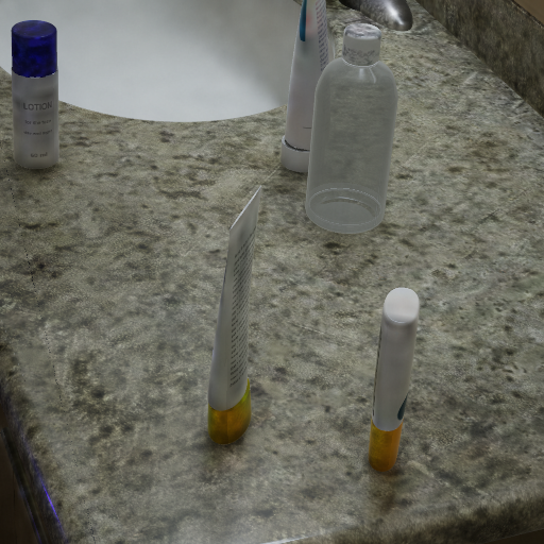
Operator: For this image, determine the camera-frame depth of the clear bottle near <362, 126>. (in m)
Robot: about 1.13 m
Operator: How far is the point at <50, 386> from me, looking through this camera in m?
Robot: about 1.01 m
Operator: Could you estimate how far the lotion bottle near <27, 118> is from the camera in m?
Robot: about 1.22 m
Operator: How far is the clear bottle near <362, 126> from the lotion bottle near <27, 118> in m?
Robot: about 0.28 m
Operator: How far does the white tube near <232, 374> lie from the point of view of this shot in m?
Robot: about 0.94 m
